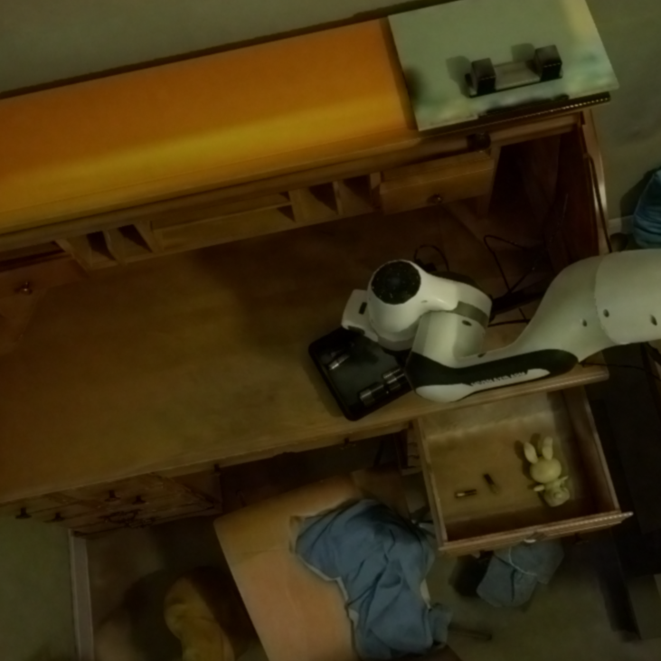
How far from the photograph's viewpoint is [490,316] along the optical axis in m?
1.250

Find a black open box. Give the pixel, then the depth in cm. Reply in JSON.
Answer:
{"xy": [373, 363], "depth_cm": 147.8}

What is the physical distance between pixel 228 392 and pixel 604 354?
1264 mm

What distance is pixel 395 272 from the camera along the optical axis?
1.059 meters

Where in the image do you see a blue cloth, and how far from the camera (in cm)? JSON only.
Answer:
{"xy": [366, 545], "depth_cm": 165.8}

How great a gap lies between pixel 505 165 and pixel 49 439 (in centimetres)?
107.3

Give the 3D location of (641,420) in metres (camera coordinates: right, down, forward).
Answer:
(0.888, 0.258, 2.172)

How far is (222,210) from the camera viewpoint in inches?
52.96

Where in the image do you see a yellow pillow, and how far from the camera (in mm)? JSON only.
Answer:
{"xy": [198, 621], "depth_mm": 1827}

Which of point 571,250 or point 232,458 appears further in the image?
point 232,458

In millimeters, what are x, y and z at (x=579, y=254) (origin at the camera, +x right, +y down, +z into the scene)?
(430, -131, 1312)

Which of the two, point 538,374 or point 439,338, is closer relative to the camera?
point 538,374

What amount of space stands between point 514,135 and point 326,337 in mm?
506

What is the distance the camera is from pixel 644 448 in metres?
2.146

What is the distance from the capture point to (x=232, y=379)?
149.6 centimetres

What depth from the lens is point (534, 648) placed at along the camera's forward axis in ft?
6.561

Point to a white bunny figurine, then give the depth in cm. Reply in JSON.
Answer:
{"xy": [556, 495], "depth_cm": 147.9}

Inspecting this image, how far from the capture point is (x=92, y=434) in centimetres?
148.3

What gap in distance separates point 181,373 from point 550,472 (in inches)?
29.64

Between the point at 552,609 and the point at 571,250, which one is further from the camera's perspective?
the point at 552,609

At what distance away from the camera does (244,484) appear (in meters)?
2.212
